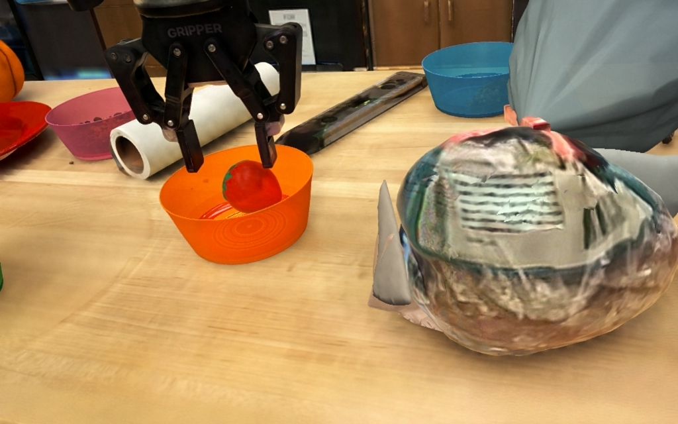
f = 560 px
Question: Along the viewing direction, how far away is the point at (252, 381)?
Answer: Maybe 12.5 inches.

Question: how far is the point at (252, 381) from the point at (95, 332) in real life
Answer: Around 5.0 inches.

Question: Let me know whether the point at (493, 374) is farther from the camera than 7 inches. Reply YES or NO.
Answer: YES

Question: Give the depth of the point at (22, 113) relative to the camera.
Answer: It's 29.4 inches away.

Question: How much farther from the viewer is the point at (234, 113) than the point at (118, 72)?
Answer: The point at (234, 113) is 8.7 inches farther back.

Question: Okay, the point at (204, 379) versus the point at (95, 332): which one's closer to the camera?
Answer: the point at (204, 379)

